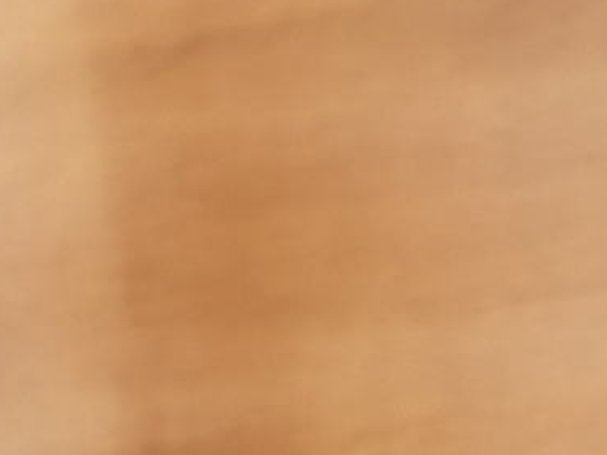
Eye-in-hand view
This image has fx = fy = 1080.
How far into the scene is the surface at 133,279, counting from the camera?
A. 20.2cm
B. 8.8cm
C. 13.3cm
C
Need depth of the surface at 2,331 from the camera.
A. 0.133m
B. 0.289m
A
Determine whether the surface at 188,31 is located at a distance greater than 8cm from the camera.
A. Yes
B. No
A
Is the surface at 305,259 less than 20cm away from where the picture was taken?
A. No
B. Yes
B
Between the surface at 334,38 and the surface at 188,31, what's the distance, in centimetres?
1.7cm
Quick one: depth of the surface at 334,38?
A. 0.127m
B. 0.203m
A
